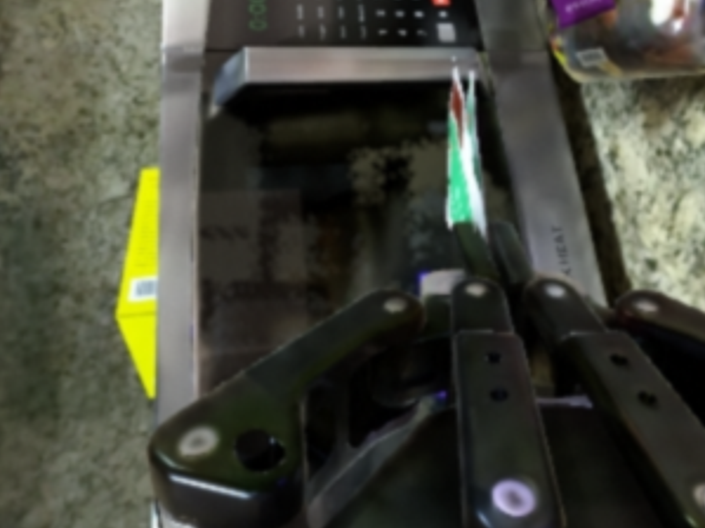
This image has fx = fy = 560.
the spot at pixel column 236, row 246 camera depth (centimetres):
32.5
less depth (the spot at pixel column 392, row 130 vs the spot at pixel column 687, row 439):
spot at pixel column 687, row 439
camera depth of the spot at pixel column 602, row 189 (centimetres):
38.5
straight-line distance the spot at pixel column 121, row 371 to the spot at pixel column 649, row 15 (centimetres):
66.7
d(the spot at pixel column 687, row 439, the spot at pixel column 602, row 189) (centimetres):
34.4
